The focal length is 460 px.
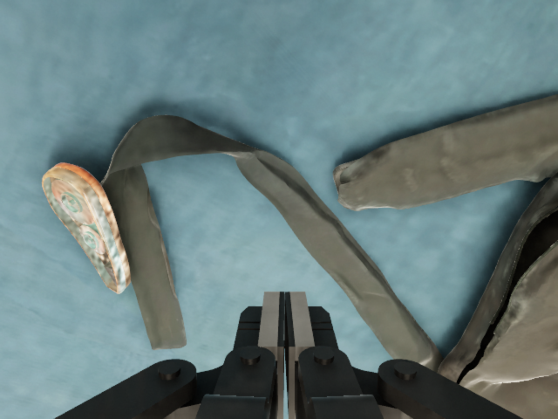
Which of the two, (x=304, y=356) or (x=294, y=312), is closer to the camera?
(x=304, y=356)

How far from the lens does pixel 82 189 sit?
230 mm

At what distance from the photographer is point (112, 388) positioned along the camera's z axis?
0.100 m

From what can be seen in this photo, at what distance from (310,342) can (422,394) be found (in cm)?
3.2

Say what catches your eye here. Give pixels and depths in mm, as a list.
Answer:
- dark grey backpack (526, 310): 247 mm

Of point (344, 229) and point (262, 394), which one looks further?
point (344, 229)

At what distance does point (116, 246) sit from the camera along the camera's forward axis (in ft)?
0.846

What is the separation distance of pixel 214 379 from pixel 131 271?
0.620 ft

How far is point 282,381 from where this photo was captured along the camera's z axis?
0.120m

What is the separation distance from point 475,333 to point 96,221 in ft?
0.764

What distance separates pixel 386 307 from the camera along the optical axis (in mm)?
302

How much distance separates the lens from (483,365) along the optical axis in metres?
0.283

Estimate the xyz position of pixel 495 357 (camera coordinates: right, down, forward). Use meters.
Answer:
(0.129, 0.088, 0.276)

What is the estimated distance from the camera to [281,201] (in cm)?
26.4

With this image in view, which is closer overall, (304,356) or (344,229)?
(304,356)

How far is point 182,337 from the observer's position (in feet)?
1.035

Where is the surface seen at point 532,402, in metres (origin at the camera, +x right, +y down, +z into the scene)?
(0.170, 0.130, 0.312)

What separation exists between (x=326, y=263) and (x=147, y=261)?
109 mm
